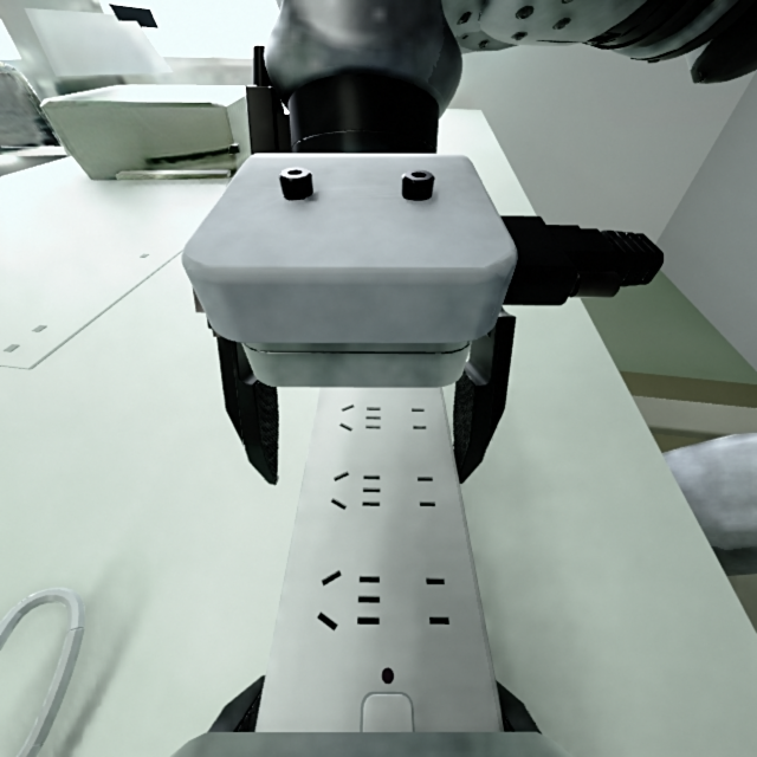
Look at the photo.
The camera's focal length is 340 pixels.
Are the gripper fingertips closer than 33 cm to the white cord seen at (49, 703)? (Y/N)
Y.
